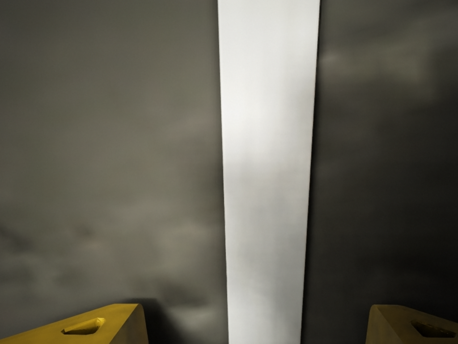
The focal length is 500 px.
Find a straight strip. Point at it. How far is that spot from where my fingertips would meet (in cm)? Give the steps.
Where the fingertips would meet: at (255, 327), depth ~ 9.5 cm
Straight strip: at (249, 52), depth ~ 7.3 cm
Forward = object depth - fingertip depth = 7.3 - 9.5 = -2.2 cm
Right of the fingertips ~ -0.2 cm
Down from the fingertips ~ -4.6 cm
Total distance = sqrt(forward**2 + right**2 + down**2) = sqrt((-2.2)**2 + (-0.2)**2 + (-4.6)**2) = 5.1 cm
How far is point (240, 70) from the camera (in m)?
0.07
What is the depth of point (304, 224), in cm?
8.6
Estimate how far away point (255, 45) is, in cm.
7.2
